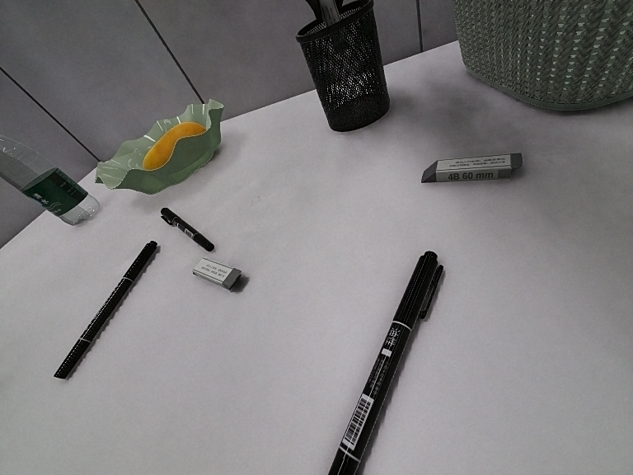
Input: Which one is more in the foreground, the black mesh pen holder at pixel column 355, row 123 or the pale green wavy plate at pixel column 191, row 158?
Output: The black mesh pen holder
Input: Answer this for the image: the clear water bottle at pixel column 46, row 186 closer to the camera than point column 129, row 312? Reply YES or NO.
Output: NO
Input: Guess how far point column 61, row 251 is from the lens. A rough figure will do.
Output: Approximately 0.41m
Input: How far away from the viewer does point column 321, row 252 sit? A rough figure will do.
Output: Approximately 0.21m
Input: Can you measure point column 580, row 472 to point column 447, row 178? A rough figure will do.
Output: Approximately 0.17m
